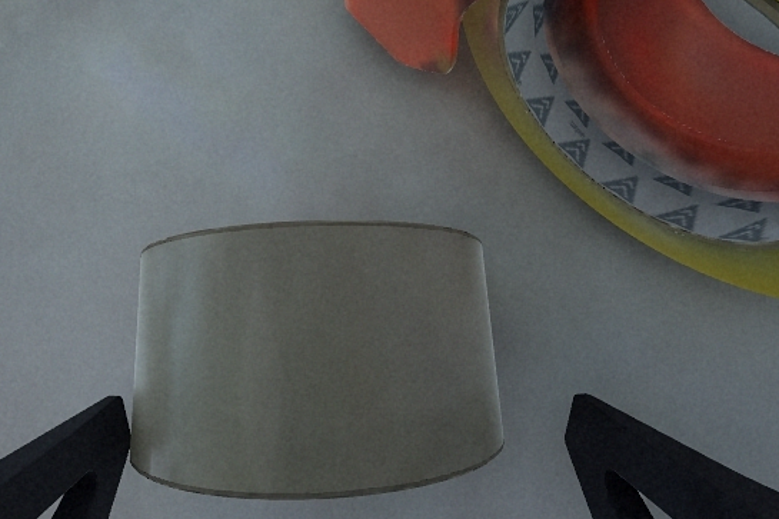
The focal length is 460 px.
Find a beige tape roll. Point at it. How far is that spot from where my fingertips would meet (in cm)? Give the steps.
Where the fingertips would meet: pixel (345, 416), depth ≈ 10.3 cm
Beige tape roll: pixel (329, 318), depth ≈ 7.8 cm
Ahead = object depth − fingertip depth = 7.8 − 10.3 = -2.5 cm
Right of the fingertips ≈ -0.4 cm
Down from the fingertips ≈ -2.8 cm
Total distance = √(ahead² + right² + down²) = √((-2.5)² + (-0.4)² + (-2.8)²) = 3.8 cm
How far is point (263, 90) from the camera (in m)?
0.189
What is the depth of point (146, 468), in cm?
8.5
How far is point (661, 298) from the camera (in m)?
0.141
